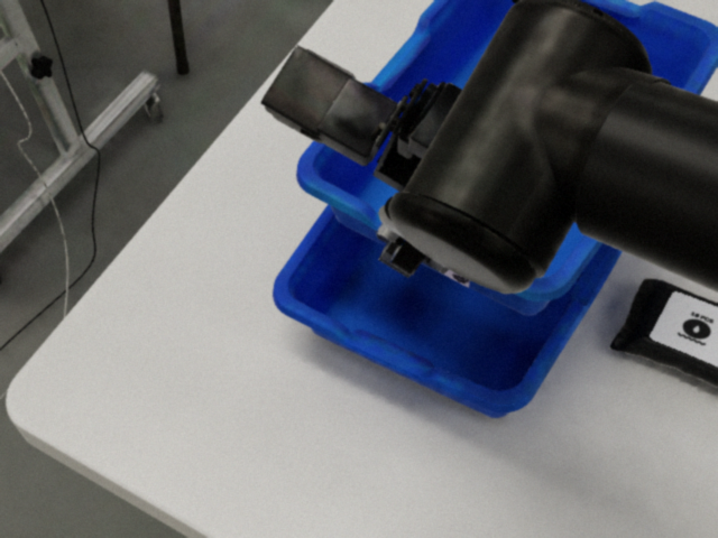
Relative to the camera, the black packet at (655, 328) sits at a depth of 0.922 metres.
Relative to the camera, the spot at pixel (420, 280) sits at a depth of 1.003 metres.
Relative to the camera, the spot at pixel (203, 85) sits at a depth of 2.224 metres.
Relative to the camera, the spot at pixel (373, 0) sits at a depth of 1.223 metres.
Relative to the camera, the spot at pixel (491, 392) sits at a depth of 0.846 metres.
